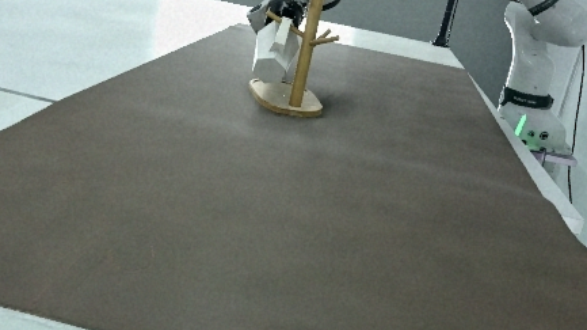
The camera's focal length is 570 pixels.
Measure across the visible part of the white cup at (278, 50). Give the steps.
Physical size ≈ 8.0 cm
Edge pixels: (256, 47), (296, 53)
Apparent size = √((296 - 256)² + (53 - 47)²) = 40 px
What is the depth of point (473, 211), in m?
0.791
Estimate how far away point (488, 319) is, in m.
0.557
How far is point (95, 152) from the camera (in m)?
0.774
